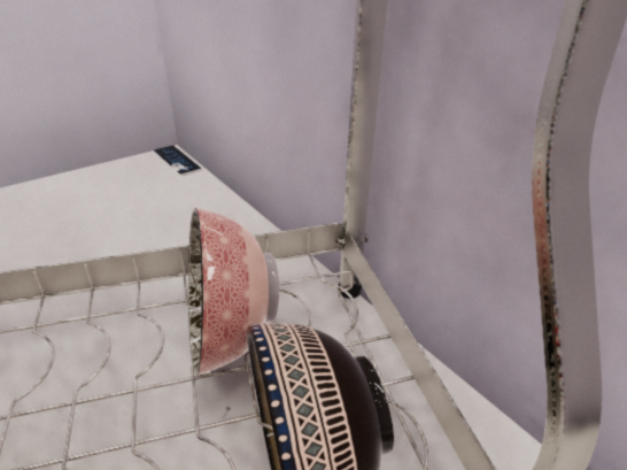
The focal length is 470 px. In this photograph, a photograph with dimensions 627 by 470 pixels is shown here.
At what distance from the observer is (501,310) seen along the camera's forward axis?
1.226 ft

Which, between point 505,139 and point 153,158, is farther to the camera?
point 153,158

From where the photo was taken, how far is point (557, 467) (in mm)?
199

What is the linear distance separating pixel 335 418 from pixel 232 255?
0.130m

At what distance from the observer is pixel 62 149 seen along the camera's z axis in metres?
0.761

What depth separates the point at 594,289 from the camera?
18.8cm

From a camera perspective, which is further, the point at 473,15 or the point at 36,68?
the point at 36,68

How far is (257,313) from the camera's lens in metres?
0.311

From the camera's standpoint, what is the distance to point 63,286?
0.398 meters

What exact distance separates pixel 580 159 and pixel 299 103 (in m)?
0.367

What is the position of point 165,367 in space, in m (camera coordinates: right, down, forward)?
(-0.125, 0.112, 0.399)

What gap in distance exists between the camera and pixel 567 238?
0.183 metres

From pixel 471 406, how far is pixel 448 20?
28.9 cm

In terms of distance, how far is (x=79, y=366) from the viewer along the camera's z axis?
1.311ft

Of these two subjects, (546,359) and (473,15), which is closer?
(546,359)

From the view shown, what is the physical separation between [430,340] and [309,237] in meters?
0.153

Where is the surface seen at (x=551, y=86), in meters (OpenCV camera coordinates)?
(0.086, -0.054, 0.170)
